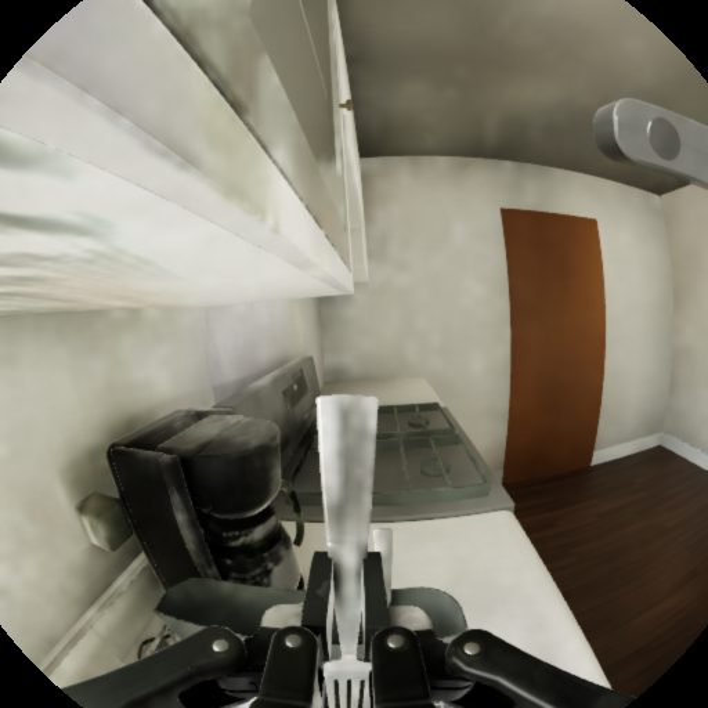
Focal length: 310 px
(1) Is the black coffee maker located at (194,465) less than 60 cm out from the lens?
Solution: yep
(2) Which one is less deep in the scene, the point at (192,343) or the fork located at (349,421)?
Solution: The fork located at (349,421), I think.
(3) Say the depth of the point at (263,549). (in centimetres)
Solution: 31.5 cm or so.
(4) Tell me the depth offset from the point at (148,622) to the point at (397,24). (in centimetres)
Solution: Roughly 39.5 cm.
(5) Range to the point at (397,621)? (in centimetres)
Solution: It's about 6.3 cm away.
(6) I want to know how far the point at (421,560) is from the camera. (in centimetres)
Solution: The depth is 44.8 cm.
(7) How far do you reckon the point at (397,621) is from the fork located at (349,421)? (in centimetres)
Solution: My estimate is 6.5 cm.
